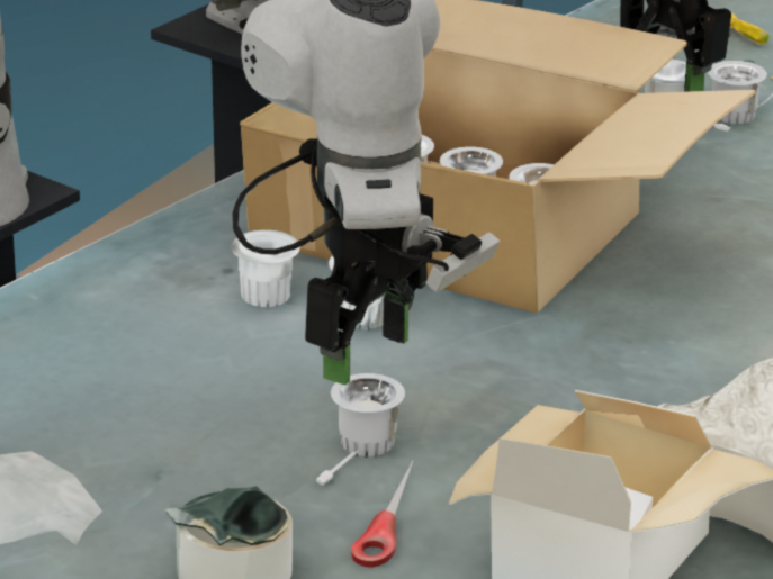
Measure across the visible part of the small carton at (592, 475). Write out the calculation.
True size ≈ 18.4 cm
Endpoints: (533, 408), (675, 569)
Apparent size = √((675 - 533)² + (569 - 408)²) = 215 px
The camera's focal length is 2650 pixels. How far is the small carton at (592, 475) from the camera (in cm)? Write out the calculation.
Distance = focal length × true size / apparent size = 2650 × 18.4 / 215 = 226.8 cm
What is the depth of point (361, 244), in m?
2.229
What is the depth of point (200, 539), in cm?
220.5
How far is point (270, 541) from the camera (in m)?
2.132
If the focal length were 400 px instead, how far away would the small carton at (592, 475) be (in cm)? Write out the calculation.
Distance = focal length × true size / apparent size = 400 × 18.4 / 215 = 34.2 cm
